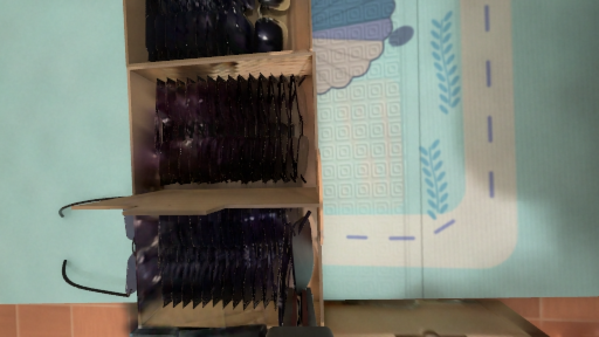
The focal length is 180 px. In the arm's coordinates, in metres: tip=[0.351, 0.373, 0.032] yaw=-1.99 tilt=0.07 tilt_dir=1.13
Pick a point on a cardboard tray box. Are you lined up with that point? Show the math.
Cardboard tray box: at (132, 33)
Going straight down, the gripper lands at: (305, 239)
Error right in the picture ≈ -0.216 m
Error up in the picture ≈ 0.273 m
Picture right, in the arm's axes = (cos(yaw), sin(yaw)) = (cos(-1.99), sin(-1.99)) = (-0.407, -0.913)
Picture up, in the arm's axes = (-sin(yaw), cos(yaw)) = (0.913, -0.407)
Move = error right * picture right + error up * picture up = -0.216 * (-0.407, -0.913) + 0.273 * (0.913, -0.407) = (0.337, 0.086) m
Goal = tip + move = (0.351, 0.373) + (0.337, 0.086) = (0.688, 0.459) m
Distance to move = sqrt(0.337^2 + 0.086^2) = 0.348 m
Lined up (within 0.02 m)? 0.348 >= 0.02, so no
